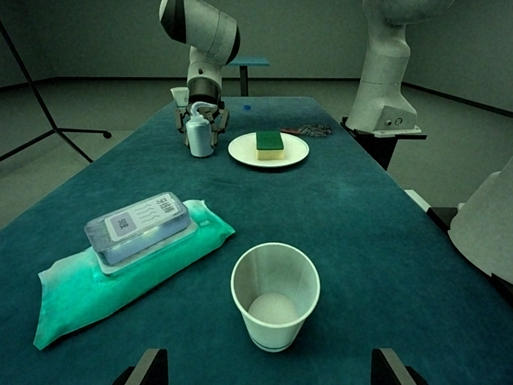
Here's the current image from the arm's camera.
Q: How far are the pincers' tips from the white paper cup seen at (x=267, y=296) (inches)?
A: 6.0
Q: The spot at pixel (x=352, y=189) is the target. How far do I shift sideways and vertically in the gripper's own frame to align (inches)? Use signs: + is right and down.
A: [6.6, -1.0]
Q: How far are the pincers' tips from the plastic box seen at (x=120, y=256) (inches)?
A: 7.8
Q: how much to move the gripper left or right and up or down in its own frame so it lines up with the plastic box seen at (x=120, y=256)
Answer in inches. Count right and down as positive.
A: [-6.0, 0.6]
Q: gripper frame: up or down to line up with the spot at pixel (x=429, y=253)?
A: down
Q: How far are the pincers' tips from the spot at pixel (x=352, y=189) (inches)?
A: 14.5
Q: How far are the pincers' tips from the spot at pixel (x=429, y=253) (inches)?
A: 11.9
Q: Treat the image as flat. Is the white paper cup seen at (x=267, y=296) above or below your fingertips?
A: above
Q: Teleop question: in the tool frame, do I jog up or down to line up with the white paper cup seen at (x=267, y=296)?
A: down
